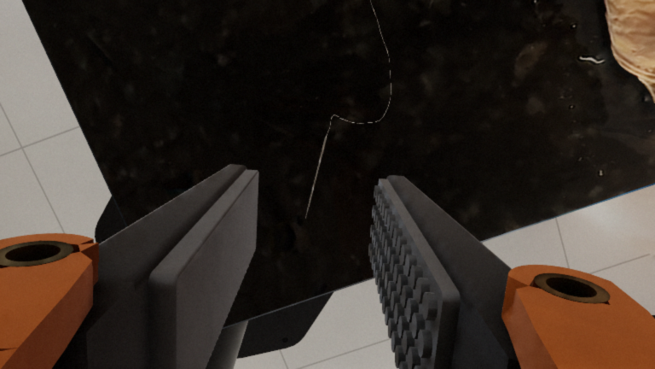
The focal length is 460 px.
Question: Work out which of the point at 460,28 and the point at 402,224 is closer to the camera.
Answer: point at 402,224

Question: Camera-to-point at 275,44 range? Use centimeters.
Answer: 18.1

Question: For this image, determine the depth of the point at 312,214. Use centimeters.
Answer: 19.5

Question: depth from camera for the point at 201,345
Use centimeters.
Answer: 6.3

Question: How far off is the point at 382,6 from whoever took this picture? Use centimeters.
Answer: 17.8

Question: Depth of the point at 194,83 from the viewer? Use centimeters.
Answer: 18.4

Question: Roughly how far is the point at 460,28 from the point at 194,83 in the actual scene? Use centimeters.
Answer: 10.7

